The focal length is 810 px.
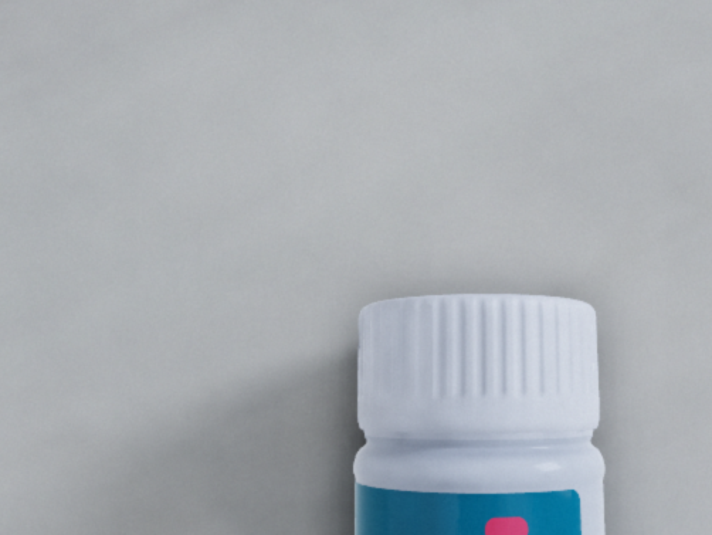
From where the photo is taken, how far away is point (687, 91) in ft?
0.463

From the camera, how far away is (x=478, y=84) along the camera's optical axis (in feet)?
0.478

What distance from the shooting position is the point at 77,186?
0.495 feet

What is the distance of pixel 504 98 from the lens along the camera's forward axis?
14.5 centimetres

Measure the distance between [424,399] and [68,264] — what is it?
77mm

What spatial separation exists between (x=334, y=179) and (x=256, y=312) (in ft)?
0.090

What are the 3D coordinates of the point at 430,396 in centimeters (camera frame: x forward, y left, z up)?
(10.4, -1.0, -1.7)

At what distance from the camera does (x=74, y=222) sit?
15.0 centimetres

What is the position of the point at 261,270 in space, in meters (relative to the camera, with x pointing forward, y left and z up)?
(0.145, 0.016, 0.000)

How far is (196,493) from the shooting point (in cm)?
14.0

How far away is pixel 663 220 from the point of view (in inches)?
5.43

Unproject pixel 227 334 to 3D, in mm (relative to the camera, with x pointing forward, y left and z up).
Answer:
(144, 22, -12)

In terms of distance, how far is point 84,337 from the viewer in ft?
0.480

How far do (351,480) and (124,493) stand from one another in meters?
0.039

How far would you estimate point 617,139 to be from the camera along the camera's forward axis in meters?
0.141
